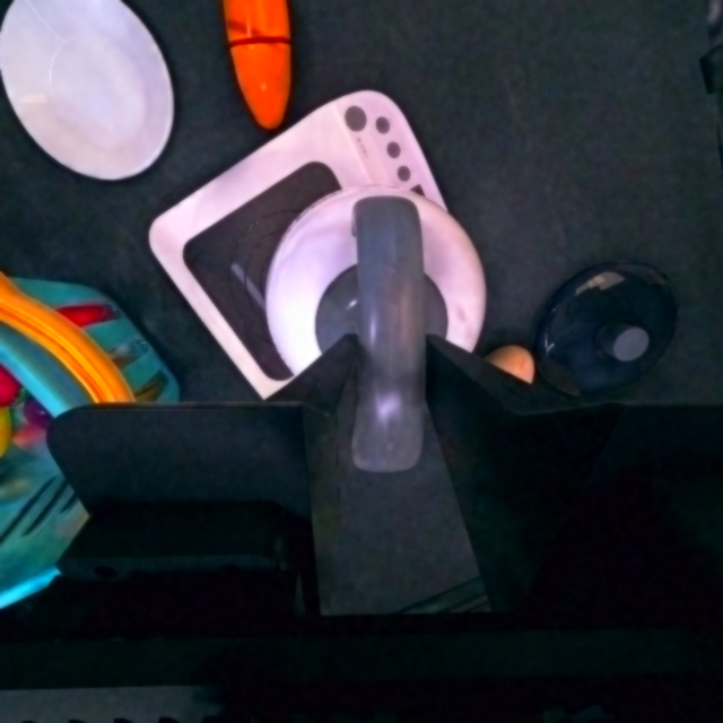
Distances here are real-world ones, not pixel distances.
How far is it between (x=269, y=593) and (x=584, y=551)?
0.144 ft

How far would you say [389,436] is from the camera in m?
0.10

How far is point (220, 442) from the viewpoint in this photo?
3.8 centimetres

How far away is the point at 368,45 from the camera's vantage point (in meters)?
0.21

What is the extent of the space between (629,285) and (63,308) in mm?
396

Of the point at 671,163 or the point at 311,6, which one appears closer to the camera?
the point at 311,6

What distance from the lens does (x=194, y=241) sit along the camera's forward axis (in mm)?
221

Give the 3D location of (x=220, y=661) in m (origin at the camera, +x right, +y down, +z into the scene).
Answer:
(-0.011, 0.024, 0.028)

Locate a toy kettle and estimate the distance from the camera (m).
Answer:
[407,245], 0.099 m

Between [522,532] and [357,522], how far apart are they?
0.33 meters

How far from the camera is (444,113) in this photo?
0.745 feet

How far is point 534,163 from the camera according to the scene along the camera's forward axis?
0.24 m

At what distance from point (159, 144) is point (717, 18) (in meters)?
0.36

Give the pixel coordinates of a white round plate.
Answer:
(87, 106)

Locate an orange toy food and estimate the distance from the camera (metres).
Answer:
(260,76), 0.193 metres

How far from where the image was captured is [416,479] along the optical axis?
1.095 ft

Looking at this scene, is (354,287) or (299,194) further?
(299,194)

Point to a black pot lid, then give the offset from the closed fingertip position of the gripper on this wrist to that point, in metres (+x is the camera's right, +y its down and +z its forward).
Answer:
[613, 353], offset (0.181, -0.002, 0.143)

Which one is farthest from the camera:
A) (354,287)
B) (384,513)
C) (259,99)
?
(384,513)

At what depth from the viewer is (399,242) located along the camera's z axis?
9.9cm

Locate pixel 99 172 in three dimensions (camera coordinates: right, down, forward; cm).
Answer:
(-17.3, -12.5, 22.5)
